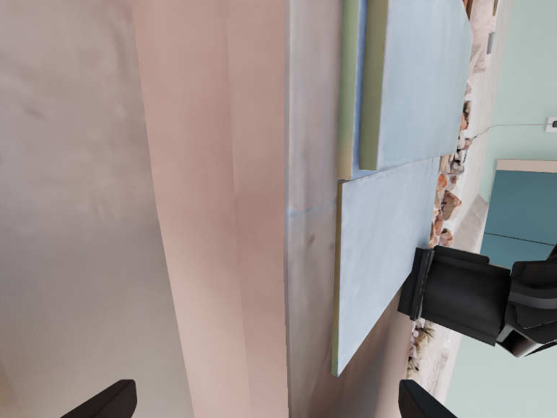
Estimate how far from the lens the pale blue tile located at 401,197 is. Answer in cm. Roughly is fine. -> 16 cm.
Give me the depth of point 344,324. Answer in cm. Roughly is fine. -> 12 cm.
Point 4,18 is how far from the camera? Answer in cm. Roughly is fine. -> 14 cm.
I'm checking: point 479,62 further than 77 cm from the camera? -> No.
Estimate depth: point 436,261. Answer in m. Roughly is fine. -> 0.21 m.
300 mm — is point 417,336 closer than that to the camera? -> No.
